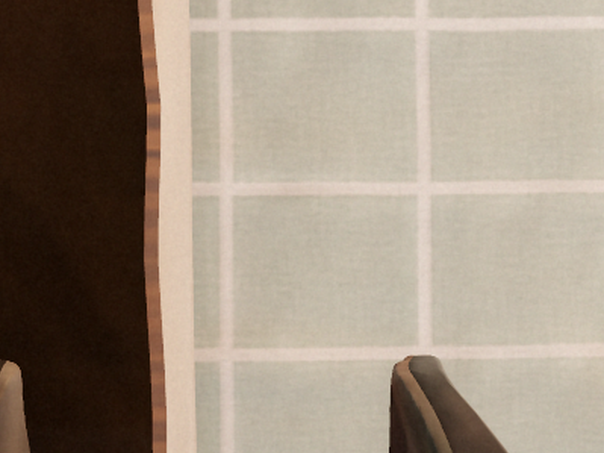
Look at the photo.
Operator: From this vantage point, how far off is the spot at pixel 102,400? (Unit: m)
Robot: 0.250m
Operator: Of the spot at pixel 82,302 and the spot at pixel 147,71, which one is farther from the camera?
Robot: the spot at pixel 82,302
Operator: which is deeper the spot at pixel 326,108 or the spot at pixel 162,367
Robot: the spot at pixel 326,108
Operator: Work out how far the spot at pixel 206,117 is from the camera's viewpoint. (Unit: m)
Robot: 0.258m
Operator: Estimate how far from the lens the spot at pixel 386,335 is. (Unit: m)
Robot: 0.259m
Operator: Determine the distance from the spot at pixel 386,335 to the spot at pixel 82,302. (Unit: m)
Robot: 0.072m
